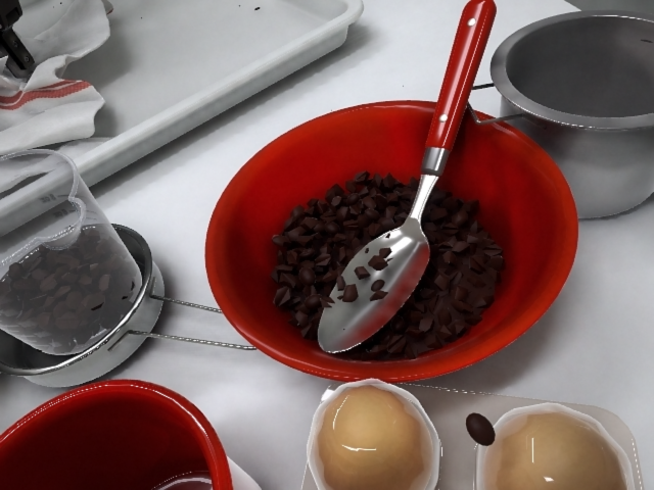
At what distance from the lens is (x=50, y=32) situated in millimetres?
520

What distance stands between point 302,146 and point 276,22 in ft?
0.83

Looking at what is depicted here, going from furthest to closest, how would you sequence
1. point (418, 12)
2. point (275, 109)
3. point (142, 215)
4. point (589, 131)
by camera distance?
point (418, 12) > point (275, 109) > point (142, 215) > point (589, 131)

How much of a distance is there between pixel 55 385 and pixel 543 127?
0.898 feet

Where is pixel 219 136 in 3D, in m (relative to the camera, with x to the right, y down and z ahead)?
(-0.083, -0.084, 0.371)

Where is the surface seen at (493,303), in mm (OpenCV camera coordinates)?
(76, 27, 220)

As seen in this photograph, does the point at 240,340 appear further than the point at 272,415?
Yes

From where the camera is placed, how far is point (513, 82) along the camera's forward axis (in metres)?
0.28

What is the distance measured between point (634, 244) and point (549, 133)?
0.246ft

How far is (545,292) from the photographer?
0.18 metres

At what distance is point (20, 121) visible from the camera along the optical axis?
417mm

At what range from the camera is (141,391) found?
15.4cm

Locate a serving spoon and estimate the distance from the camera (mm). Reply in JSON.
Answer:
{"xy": [409, 273], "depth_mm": 229}

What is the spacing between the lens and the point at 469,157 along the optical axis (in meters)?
0.25

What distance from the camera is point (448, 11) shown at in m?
0.42

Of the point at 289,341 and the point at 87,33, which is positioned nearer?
the point at 289,341

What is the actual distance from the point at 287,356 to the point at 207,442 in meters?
0.05

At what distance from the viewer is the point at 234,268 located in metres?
0.22
